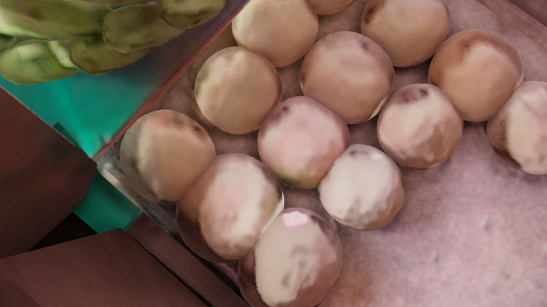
* **the rounded tan food seen at (156, 148) z distance from camera:** 0.531 m.
* **pixel (236, 156) observed depth:** 0.543 m.
* **pixel (483, 123)–pixel (236, 156) distance:** 0.217 m.
* **camera depth of pixel (495, 76):** 0.538 m.
* **depth at pixel (212, 88):** 0.545 m.
* **pixel (205, 198) z-depth:** 0.527 m.
